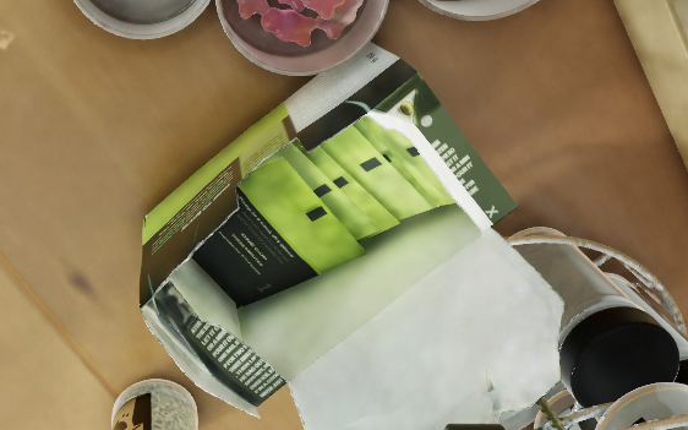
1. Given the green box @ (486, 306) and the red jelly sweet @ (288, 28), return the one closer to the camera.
The green box is nearer the lens.
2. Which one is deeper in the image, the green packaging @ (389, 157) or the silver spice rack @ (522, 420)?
The silver spice rack is further away.
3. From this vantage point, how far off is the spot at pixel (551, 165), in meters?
It's roughly 0.427 m from the lens.
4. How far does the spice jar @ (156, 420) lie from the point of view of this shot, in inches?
15.7 in.
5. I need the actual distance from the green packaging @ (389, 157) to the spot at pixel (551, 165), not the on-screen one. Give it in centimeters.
My estimate is 11.0 cm.
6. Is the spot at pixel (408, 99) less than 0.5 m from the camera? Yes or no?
Yes
